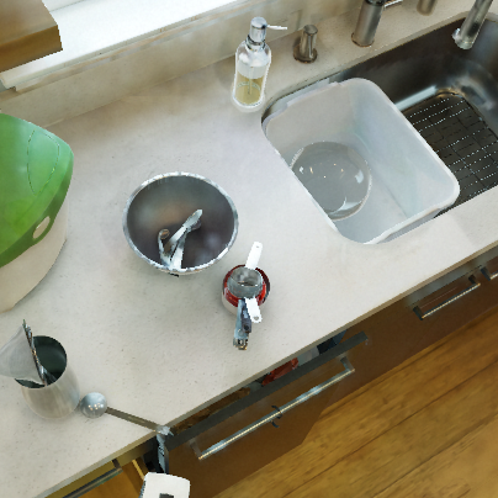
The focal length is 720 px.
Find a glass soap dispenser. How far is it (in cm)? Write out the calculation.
Location: (252, 73)
Opposite edges: (235, 56), (268, 67)
Apparent size = sqrt((268 - 235)^2 + (67 - 56)^2) = 35 px
Actual size: about 6.5 cm
Depth = focal length * actual size / apparent size = 720 * 6.5 / 35 = 133.7 cm
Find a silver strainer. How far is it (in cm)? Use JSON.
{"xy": [26, 363], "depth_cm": 95.2}
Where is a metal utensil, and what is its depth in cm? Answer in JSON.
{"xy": [195, 223], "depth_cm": 127.8}
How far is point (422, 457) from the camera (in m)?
2.15
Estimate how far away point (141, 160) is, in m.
1.37
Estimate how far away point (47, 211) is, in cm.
106.2
